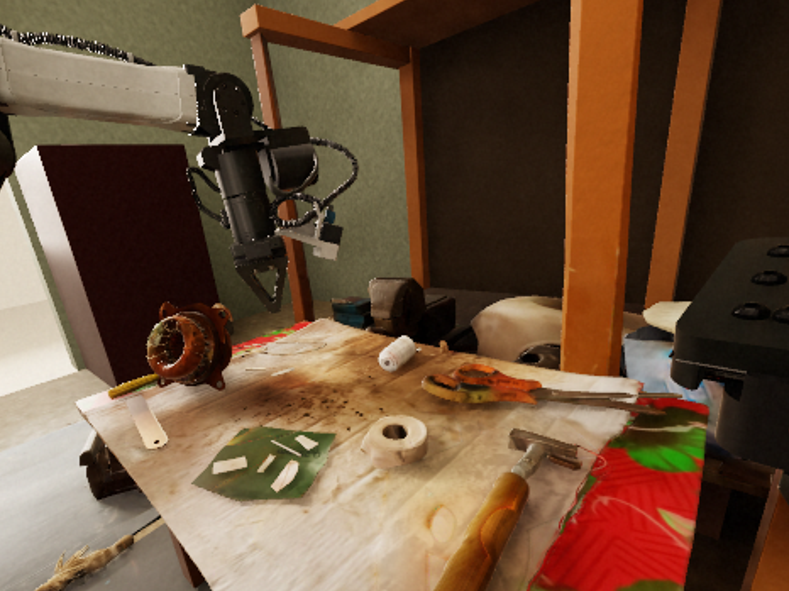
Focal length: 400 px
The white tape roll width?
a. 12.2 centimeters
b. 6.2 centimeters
b
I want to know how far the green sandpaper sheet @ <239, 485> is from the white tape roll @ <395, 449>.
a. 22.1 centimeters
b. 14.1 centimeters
b
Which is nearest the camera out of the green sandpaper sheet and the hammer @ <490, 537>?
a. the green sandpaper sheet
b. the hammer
b
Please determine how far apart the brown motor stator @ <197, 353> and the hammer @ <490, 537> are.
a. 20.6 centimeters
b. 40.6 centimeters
b
